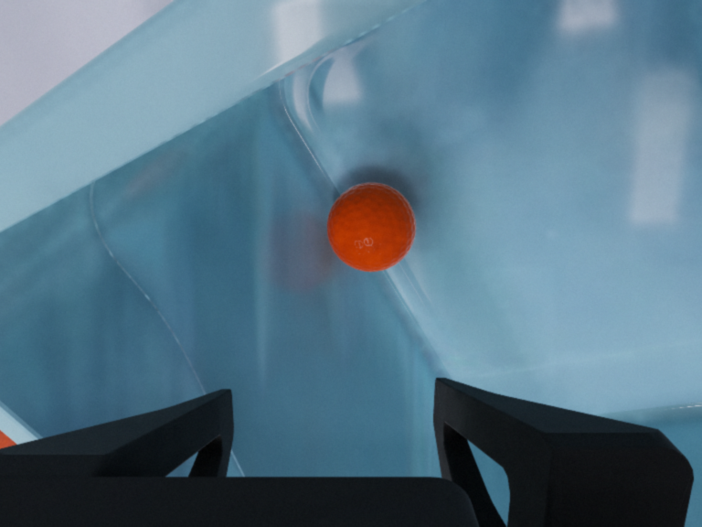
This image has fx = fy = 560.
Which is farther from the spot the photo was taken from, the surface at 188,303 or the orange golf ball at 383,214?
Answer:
the orange golf ball at 383,214
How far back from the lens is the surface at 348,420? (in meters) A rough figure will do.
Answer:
approx. 0.26 m
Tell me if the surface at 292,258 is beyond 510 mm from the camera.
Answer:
no
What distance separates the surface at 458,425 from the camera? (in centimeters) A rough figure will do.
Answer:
approx. 13 cm
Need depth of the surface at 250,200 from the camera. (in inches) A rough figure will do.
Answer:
approx. 9 in
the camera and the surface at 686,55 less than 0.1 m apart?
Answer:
no
